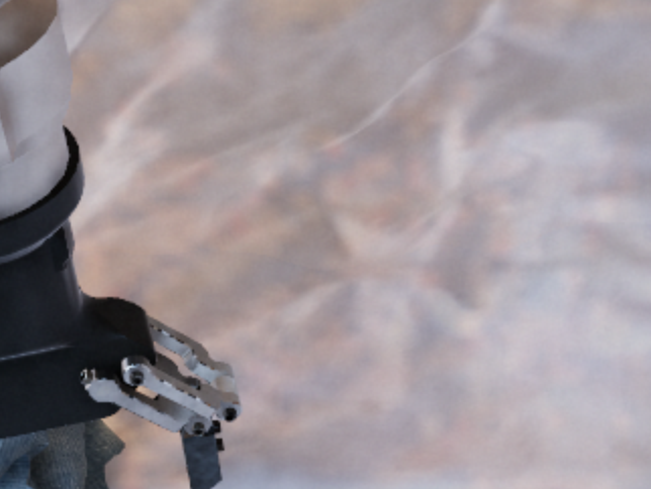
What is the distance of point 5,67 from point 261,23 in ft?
3.389

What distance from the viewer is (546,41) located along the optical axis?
134.2 centimetres

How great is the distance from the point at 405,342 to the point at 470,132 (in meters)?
0.319

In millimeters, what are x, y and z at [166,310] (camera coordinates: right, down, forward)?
(-99, 41, 932)

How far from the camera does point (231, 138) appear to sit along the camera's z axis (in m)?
1.191

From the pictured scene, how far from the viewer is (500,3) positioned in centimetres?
144.4

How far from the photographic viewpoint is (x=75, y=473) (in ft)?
2.248

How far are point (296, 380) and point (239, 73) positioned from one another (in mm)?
571

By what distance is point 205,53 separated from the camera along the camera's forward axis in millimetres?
1380

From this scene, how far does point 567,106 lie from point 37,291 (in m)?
0.720

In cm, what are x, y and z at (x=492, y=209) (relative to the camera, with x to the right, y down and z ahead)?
(11.1, -2.3, 102.6)

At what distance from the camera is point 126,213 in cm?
105.2

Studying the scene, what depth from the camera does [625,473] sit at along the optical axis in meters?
0.745

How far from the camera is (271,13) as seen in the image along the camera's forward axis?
1471 mm

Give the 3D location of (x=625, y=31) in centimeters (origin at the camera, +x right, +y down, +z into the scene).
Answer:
(25.5, -18.1, 132.7)

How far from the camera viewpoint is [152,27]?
4.808 ft
